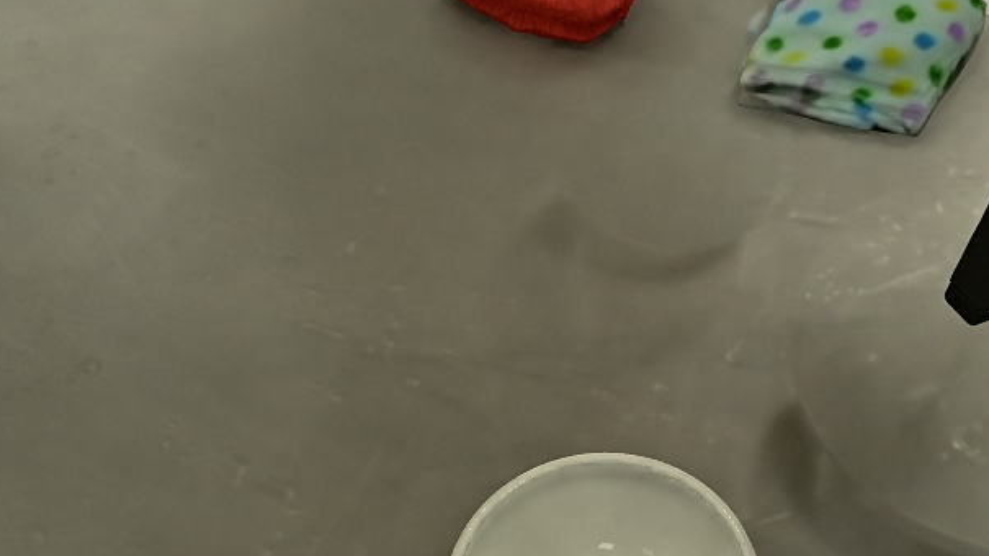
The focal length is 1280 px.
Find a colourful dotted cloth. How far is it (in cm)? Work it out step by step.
Location: (808, 59)
Edge pixels: (766, 24), (966, 64)
Span in pixels = √((966 - 766)² + (64 - 24)²) = 204 px
Real span ≈ 11.3 cm
Depth = focal length × real span / span in pixels = 1280 × 11.3 / 204 = 70.9 cm
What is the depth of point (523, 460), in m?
0.59
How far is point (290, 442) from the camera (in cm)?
59.9
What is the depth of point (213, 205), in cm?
69.6
